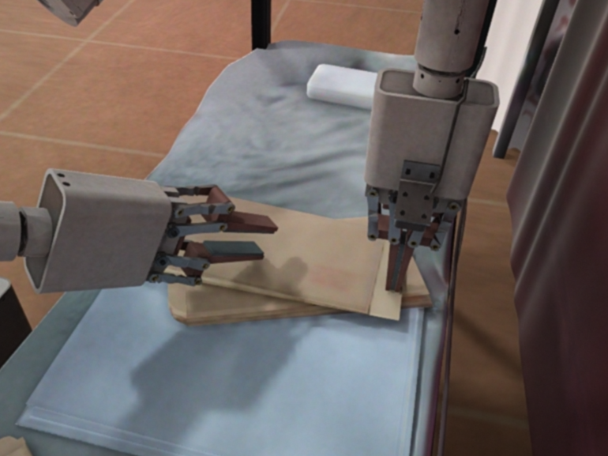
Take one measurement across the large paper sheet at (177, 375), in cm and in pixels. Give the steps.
Real size ≈ 29.9 cm
Edge pixels: (54, 360), (405, 405)
Apparent size = √((405 − 54)² + (405 − 360)²) = 354 px
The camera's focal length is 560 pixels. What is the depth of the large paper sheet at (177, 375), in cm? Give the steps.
Depth = focal length × real size ÷ apparent size = 560 × 29.9 ÷ 354 = 47.3 cm
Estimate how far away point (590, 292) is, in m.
0.77
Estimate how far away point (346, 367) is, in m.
0.48
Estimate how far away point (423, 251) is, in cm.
59.5
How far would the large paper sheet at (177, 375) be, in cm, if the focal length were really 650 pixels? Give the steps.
Depth = focal length × real size ÷ apparent size = 650 × 29.9 ÷ 354 = 54.9 cm
